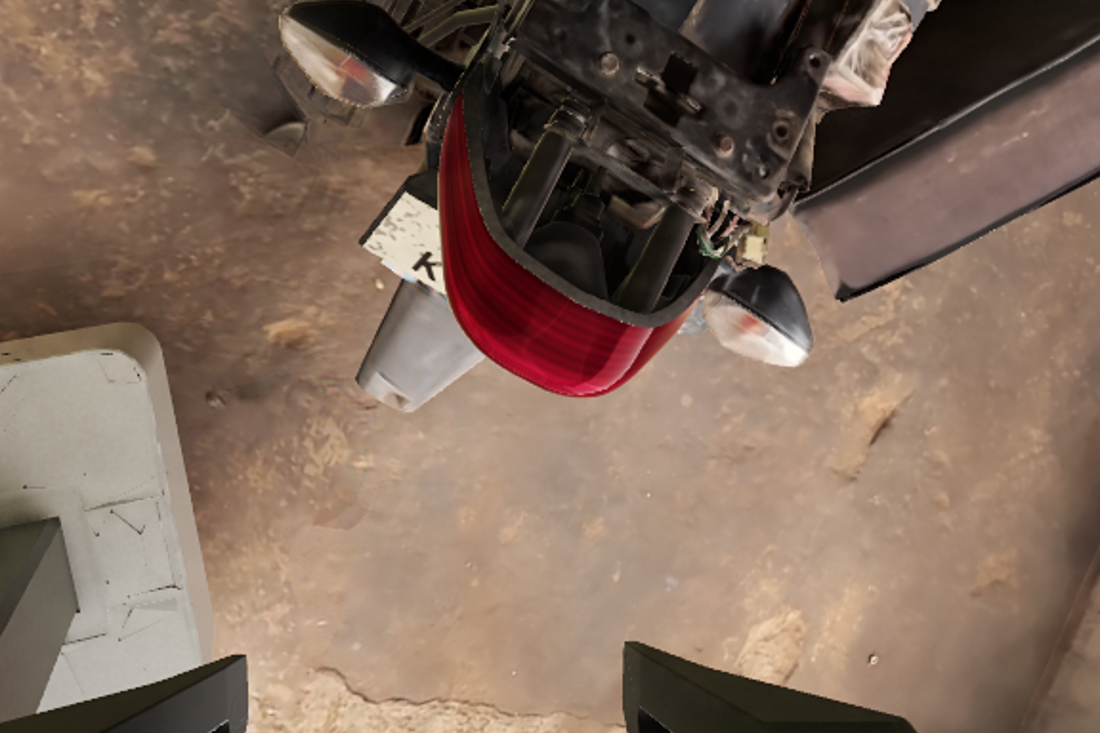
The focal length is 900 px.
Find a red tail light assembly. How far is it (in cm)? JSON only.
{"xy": [514, 233], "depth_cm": 51.4}
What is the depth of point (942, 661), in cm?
167.6
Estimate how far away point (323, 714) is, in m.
1.42
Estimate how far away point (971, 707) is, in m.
1.70
